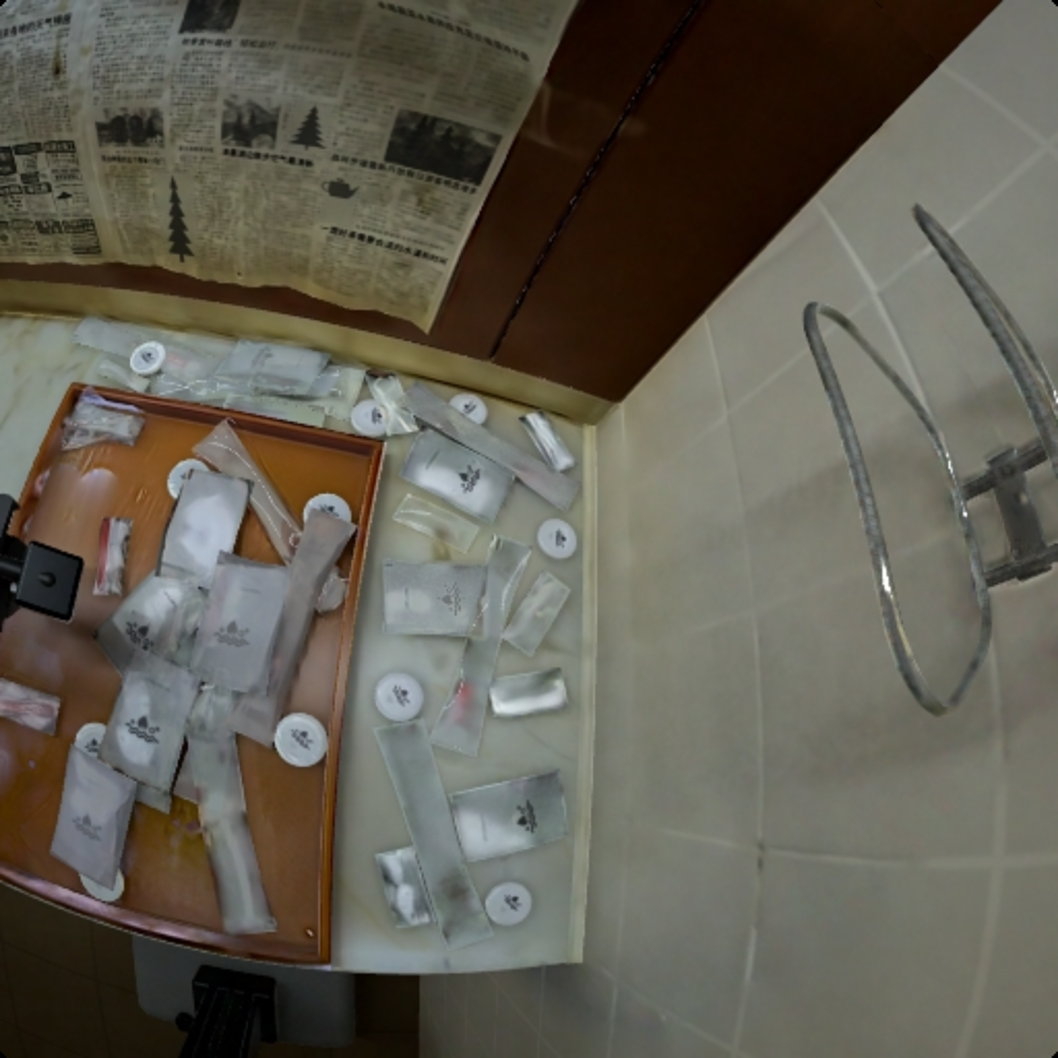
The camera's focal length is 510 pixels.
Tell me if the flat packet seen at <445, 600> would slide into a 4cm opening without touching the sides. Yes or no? no
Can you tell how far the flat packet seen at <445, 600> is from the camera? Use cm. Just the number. 45.0
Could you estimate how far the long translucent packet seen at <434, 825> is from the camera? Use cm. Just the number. 37.4
